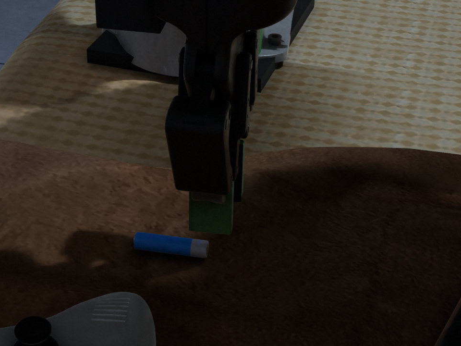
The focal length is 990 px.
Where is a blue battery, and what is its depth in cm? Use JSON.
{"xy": [174, 246], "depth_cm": 57.7}
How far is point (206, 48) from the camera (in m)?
0.46
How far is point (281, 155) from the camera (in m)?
0.70
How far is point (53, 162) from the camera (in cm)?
66.5
